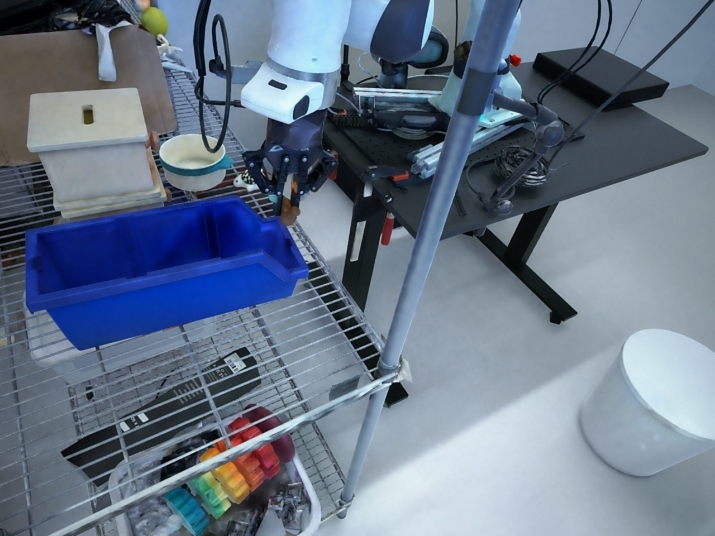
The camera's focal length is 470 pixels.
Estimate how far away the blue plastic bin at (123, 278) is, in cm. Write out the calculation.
Physical span: about 36.8 cm
Opposite edges: (25, 294), (298, 248)
Apparent span = sqrt((298 - 25)^2 + (294 - 248)^2) = 277 px
Distance from the camera = focal length * physical span / apparent span = 470 * 36.8 / 277 = 62.4 cm
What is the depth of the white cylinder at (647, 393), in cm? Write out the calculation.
Physical span: about 42.2 cm
Opposite edges: (647, 328), (647, 475)
Apparent span = 475 - 328 = 147 px
Distance from the camera = focal length * physical span / apparent span = 470 * 42.2 / 147 = 134.9 cm
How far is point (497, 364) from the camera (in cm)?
160.3
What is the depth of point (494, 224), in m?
2.14
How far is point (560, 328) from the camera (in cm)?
175.4
